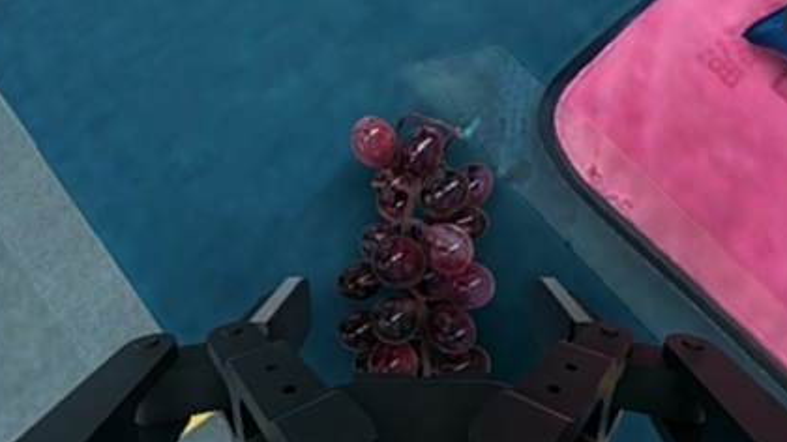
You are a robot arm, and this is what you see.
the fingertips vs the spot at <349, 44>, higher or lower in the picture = lower
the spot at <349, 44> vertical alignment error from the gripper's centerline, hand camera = 0.111 m up
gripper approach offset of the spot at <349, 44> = 0.100 m
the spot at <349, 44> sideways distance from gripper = 0.041 m left
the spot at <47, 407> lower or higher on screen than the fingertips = lower
